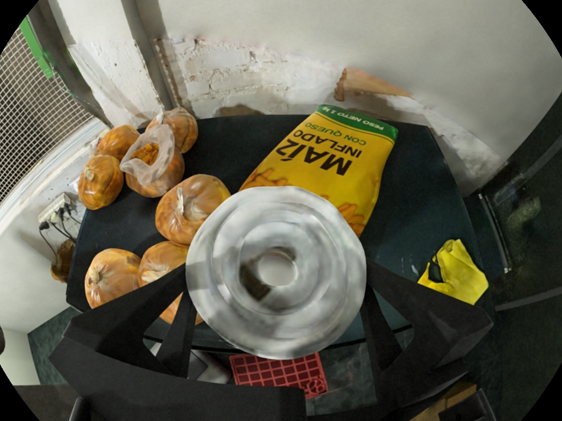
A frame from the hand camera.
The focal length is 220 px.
Now find how far the yellow plastic packaging located at 465,280 is from the tied clear snack bag located at 104,178. Report lengths in inches. Digits only. 36.3
Estimate how far from the lens the tied clear snack bag located at 104,178 is. Report lengths in inches. Digits only. 16.7
What's the depth to the white wall power strip located at 53,208? Report lengths in inches. Digits only. 24.2
Does the yellow plastic packaging located at 465,280 lie beyond 30 inches of the camera? (yes/no) no
quick q: the surface at 153,185 under 30 inches from the cam? (yes/no) yes
Depth to the surface at 338,262, please. Report lengths in inches. Digits only. 3.8
The surface at 82,262 is how far from the camera? Report lengths in inches. Digits only. 16.3
